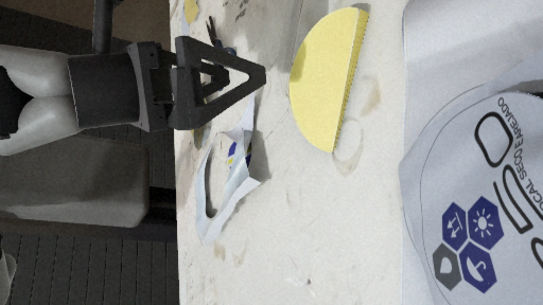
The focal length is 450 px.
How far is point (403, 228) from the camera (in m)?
0.290
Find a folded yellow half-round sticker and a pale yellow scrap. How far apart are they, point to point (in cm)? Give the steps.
Folded yellow half-round sticker: pixel (319, 92), depth ≈ 38.1 cm
Pale yellow scrap: pixel (188, 18), depth ≈ 81.9 cm
Difference across the image ≈ 27.6 cm
Depth difference = 81.9 - 38.1 = 43.8 cm
Total distance = √(difference across the image² + depth difference²) = √(27.6² + 43.8²) = 51.8 cm
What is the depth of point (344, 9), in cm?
36.6
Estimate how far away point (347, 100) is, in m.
0.366
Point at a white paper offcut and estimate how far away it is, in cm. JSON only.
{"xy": [233, 185], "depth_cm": 47.9}
